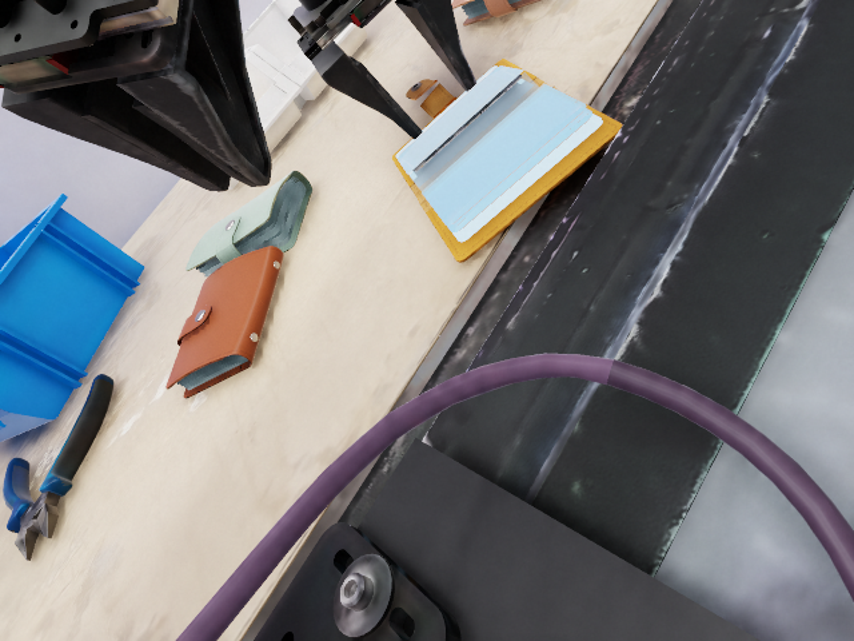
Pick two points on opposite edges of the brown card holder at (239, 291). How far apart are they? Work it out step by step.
Actual size ≈ 11.0 cm
Edge pixels: (203, 391), (245, 254)
Size in the image = sqrt((245 - 203)^2 + (391 - 254)^2) = 143 px
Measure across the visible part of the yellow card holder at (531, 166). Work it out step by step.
Actual size ≈ 10.3 cm
Edge pixels: (418, 200), (555, 88)
Size in the image = sqrt((555 - 418)^2 + (200 - 88)^2) = 177 px
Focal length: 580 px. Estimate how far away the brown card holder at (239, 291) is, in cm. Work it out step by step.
Depth = focal length * actual size / size in the image = 580 * 11.0 / 143 = 44.6 cm
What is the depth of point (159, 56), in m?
0.156
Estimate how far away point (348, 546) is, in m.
0.197
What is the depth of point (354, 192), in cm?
44.2
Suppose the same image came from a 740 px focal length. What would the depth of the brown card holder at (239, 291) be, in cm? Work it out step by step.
Depth = focal length * actual size / size in the image = 740 * 11.0 / 143 = 56.9 cm
